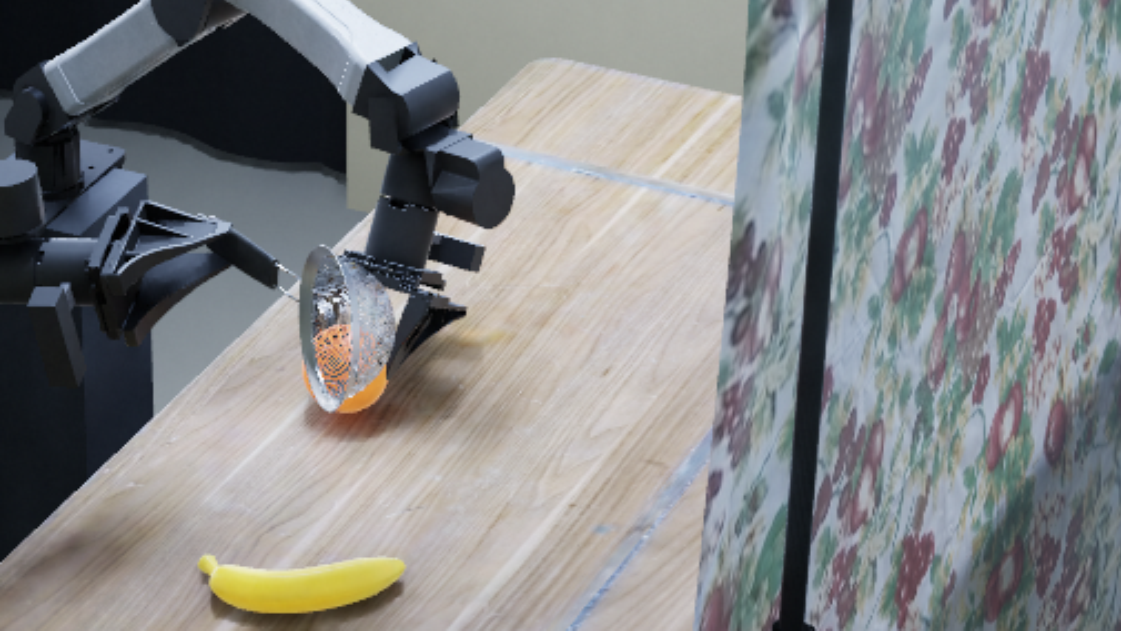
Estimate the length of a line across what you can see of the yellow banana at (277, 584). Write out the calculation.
Actual size ≈ 15.0 cm
Edge pixels: (208, 583), (388, 586)
Size in the image = sqrt((388 - 208)^2 + (586 - 583)^2) = 180 px
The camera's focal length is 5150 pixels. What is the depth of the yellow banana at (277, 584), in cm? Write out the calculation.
Distance from the camera = focal length * actual size / size in the image = 5150 * 15.0 / 180 = 429.2 cm
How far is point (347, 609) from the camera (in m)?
4.308
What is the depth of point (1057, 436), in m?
4.607
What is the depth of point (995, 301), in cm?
436.0
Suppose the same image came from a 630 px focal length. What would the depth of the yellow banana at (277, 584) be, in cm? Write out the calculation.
Distance from the camera = focal length * actual size / size in the image = 630 * 15.0 / 180 = 52.5 cm
